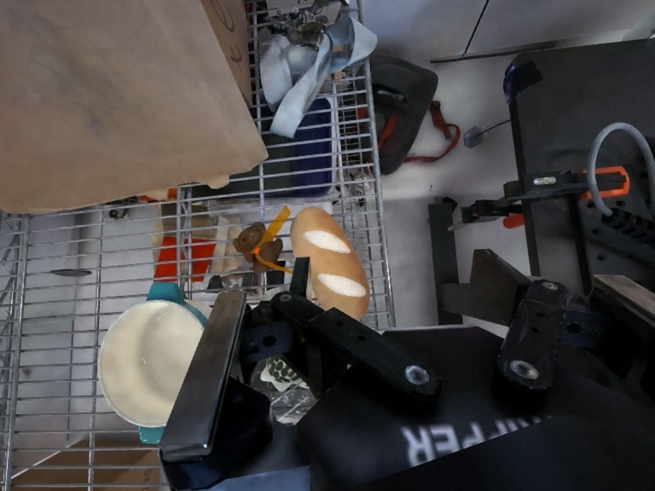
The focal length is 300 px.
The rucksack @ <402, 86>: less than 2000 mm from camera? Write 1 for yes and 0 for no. 1
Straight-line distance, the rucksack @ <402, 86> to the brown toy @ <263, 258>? 894 mm
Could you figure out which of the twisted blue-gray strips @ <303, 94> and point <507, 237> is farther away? Point <507, 237> lies farther out.
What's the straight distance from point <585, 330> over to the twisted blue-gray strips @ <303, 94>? About 369 mm apart.
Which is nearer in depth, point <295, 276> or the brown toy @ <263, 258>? Looks like point <295, 276>.
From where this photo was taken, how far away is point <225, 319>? 96 mm from the camera.
